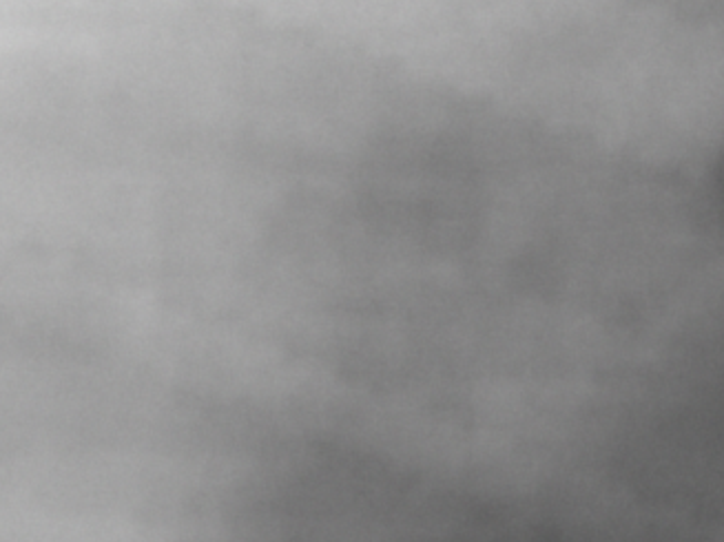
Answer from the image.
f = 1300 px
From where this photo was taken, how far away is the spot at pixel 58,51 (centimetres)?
10.7 centimetres
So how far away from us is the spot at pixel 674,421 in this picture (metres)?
0.109 metres
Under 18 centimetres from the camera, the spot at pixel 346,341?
Yes
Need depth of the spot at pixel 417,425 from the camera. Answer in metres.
0.108 metres
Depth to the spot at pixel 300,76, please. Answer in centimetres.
10.9 centimetres
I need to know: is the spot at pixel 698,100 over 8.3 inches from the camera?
No
